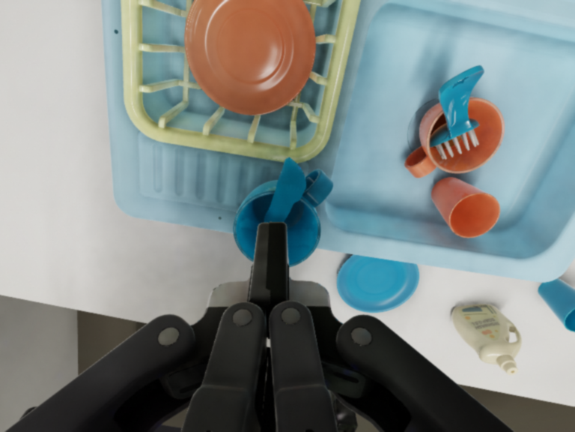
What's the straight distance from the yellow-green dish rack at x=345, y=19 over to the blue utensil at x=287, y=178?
About 0.105 metres.
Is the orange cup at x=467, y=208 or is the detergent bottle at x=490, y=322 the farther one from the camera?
The detergent bottle.
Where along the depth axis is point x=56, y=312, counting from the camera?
About 1.137 metres.
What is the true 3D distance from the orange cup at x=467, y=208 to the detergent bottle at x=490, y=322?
About 0.177 metres.
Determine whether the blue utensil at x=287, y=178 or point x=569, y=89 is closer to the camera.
The blue utensil at x=287, y=178.
